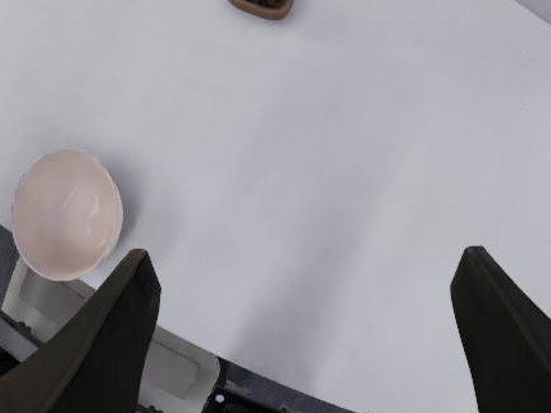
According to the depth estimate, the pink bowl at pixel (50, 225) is 41.1 centimetres from the camera.
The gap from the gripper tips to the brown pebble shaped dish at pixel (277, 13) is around 43.5 centimetres.
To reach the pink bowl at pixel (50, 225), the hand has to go left.
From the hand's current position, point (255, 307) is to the left.
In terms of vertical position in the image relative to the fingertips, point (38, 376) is further down.
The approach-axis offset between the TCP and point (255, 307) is 18.6 centimetres.
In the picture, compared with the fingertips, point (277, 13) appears higher.
